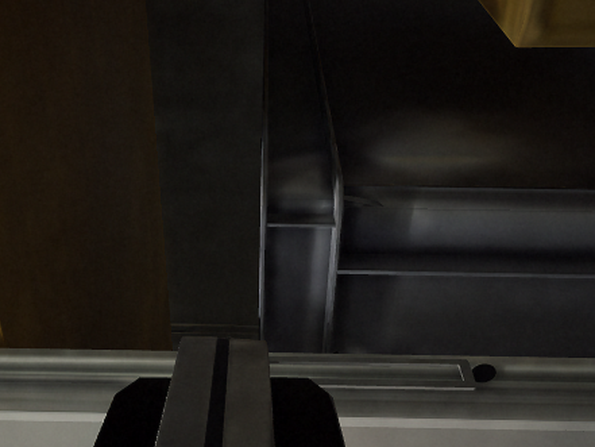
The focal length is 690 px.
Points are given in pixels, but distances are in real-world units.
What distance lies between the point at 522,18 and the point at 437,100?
195 millimetres

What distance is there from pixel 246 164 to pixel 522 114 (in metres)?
0.576

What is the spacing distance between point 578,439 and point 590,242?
11.4 cm

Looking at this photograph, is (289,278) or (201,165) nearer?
(289,278)

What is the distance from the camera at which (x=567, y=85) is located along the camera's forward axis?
56.2 cm

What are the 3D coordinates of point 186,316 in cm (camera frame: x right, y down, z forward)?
(-19.4, 16.3, 119.3)

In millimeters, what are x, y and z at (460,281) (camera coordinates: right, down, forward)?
(99, 35, 426)

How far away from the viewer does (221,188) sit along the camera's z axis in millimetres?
1054

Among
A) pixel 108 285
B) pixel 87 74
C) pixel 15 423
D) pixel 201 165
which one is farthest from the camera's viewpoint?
pixel 201 165

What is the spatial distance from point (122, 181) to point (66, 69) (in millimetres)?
230

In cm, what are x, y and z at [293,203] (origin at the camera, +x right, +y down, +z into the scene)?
(-0.2, -1.1, 38.6)

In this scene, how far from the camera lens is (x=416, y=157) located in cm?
44.5

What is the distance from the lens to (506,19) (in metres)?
0.352

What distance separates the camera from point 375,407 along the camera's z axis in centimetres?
39.9

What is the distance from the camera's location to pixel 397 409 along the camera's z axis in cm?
39.8

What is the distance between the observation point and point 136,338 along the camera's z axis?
845 mm

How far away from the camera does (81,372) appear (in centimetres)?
39.7

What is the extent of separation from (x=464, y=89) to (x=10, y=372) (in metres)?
0.387

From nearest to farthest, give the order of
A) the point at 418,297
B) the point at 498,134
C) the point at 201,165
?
1. the point at 418,297
2. the point at 498,134
3. the point at 201,165

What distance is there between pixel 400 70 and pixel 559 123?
140mm

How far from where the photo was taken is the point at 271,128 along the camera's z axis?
0.462 meters

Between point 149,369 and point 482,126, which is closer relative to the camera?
point 149,369

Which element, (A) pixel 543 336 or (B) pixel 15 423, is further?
(A) pixel 543 336
